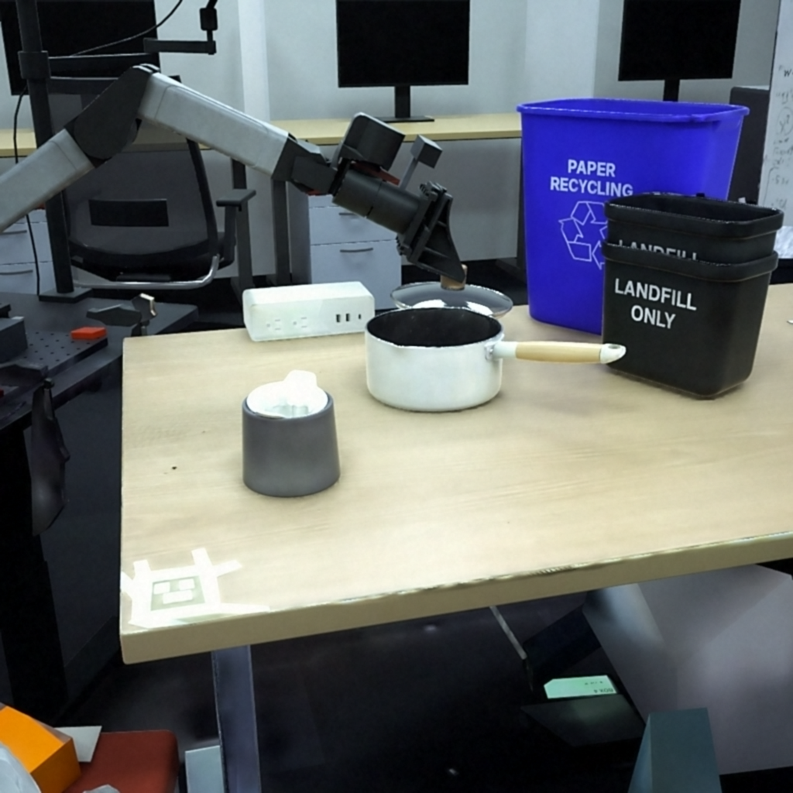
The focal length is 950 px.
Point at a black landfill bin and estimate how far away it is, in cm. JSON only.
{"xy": [657, 301], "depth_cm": 111.6}
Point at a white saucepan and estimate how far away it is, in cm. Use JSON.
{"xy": [420, 343], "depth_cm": 121.9}
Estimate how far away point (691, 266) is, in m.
1.062
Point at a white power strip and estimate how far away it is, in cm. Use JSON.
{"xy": [264, 315], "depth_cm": 132.0}
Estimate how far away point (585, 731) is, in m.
1.629
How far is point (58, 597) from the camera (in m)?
2.075
